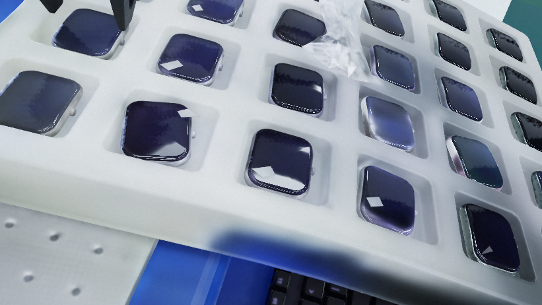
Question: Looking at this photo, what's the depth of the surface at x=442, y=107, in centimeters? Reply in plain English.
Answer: I'd say 38 cm.

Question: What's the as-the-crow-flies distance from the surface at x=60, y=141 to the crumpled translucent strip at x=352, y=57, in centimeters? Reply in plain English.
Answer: Looks like 22 cm.

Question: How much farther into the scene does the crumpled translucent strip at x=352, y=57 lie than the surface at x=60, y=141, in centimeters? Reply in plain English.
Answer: Estimated 11 cm.

